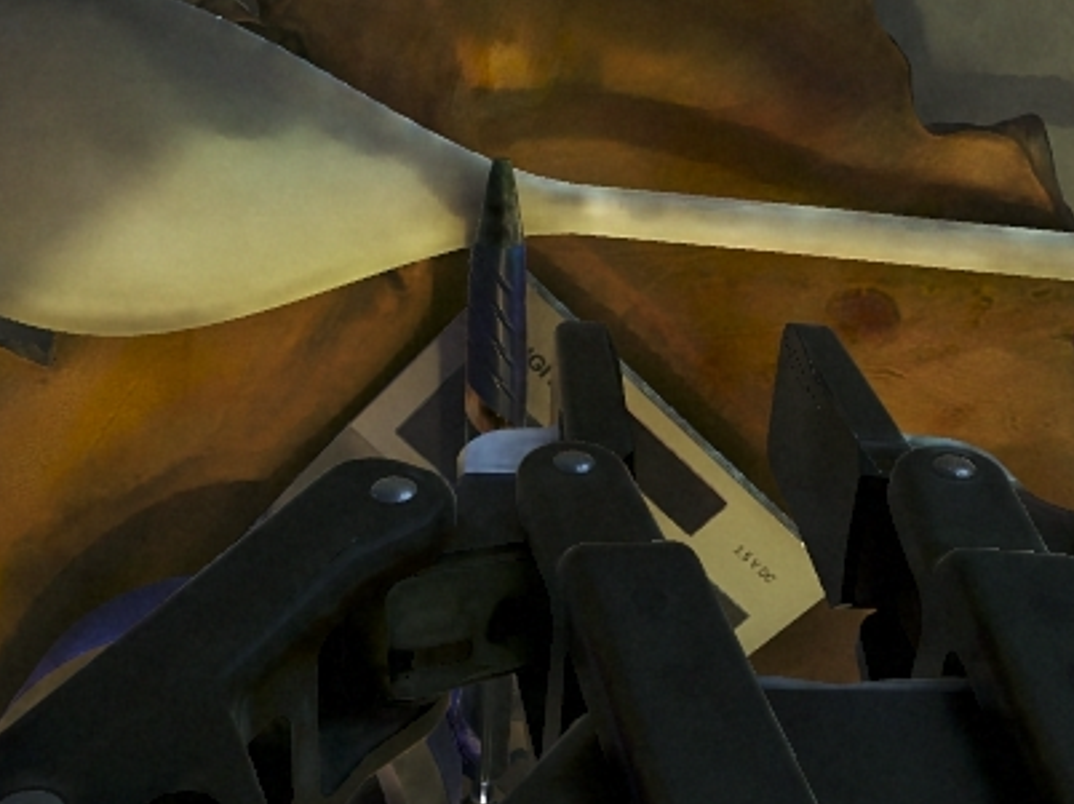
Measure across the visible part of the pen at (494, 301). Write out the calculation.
Physical size ~ 1.0 cm
Edges: (468, 301), (526, 301)
Apparent size = 526 - 468 = 58 px
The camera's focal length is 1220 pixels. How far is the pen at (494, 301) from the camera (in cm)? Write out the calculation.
Distance from the camera = focal length * physical size / apparent size = 1220 * 1.0 / 58 = 21.0 cm
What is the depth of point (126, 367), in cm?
23.6
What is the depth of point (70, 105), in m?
0.213
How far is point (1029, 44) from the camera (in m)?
0.290
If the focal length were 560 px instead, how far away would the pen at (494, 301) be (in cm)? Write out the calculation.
Distance from the camera = focal length * physical size / apparent size = 560 * 1.0 / 58 = 9.7 cm
